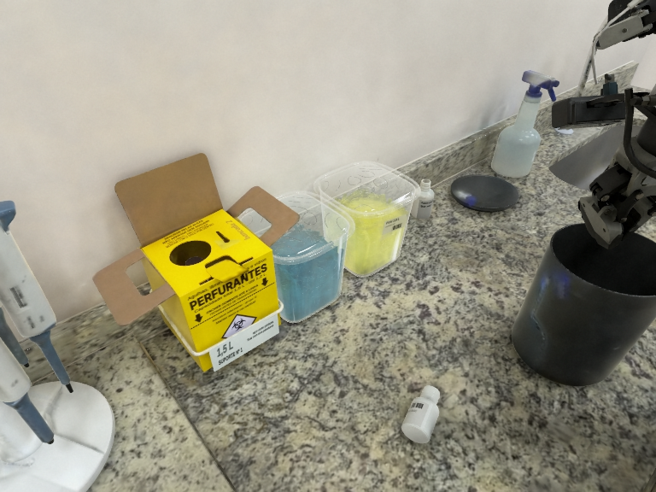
<question>Need depth of the white bottle at [413, 423] from the camera. Measure in centimeters. Digits only.</question>
<answer>46.1</answer>
<question>Given 100 centimetres, is the point at [61, 58] nearer the camera than that?</question>
<answer>yes</answer>
<question>Determine the distance from the white bottle at [413, 423] to the hanging pipette at [19, 288]. Measure in centimeters. Digits only.</question>
<answer>39.3</answer>
